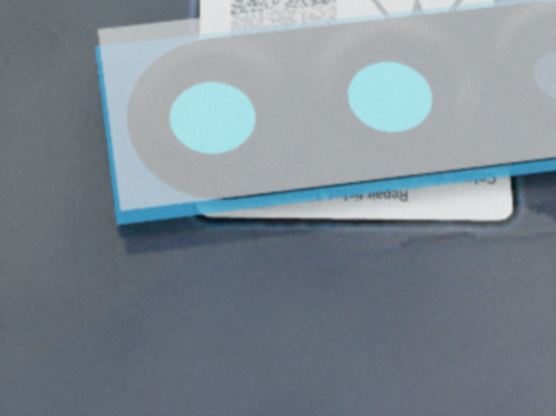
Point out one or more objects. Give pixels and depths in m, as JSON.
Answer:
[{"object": "rectangular film", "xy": [299, 96], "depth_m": 0.110}]

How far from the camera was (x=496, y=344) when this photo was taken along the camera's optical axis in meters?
0.106

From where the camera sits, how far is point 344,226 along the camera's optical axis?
0.110m

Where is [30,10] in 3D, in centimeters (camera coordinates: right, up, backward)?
(-2.0, 1.6, -11.8)

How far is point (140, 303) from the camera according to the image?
0.348ft

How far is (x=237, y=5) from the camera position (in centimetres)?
11.9

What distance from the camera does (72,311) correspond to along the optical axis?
10.6 cm

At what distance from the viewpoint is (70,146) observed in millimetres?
112

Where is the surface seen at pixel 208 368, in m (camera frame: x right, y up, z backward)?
(-0.005, -0.012, -0.104)

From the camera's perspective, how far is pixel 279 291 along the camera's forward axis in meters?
0.107

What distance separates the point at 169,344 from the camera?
10.5cm
